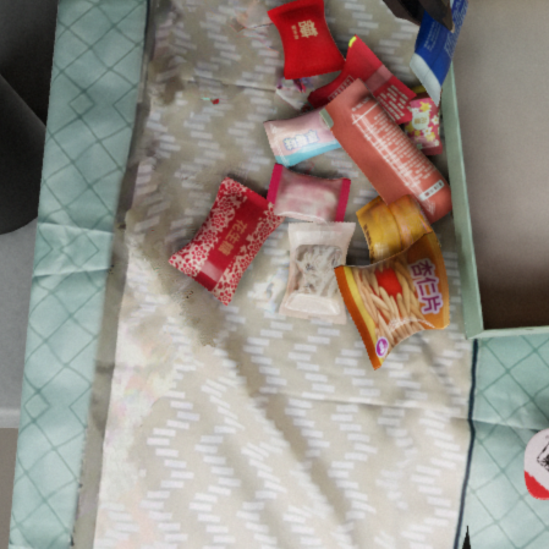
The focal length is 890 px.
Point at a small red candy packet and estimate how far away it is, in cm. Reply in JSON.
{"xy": [311, 45], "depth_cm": 65.9}
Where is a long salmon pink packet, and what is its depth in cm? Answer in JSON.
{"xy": [347, 117], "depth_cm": 63.5}
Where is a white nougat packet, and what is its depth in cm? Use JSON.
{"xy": [316, 252], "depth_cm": 63.2}
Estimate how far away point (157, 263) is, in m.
0.636
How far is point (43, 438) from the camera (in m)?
0.612
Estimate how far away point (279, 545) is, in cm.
60.9
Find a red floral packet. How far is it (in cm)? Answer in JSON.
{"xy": [250, 221], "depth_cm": 63.3}
